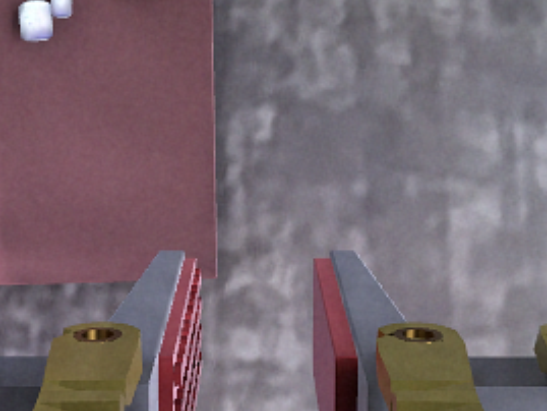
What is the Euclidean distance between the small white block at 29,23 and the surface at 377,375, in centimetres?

Approx. 20.6 centimetres

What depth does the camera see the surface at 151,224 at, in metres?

Approx. 0.316 metres

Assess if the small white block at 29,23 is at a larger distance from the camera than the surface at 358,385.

Yes

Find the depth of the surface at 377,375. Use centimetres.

Approx. 13.5 centimetres

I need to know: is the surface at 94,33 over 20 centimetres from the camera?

Yes

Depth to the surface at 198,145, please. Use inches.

Approx. 12.5 inches

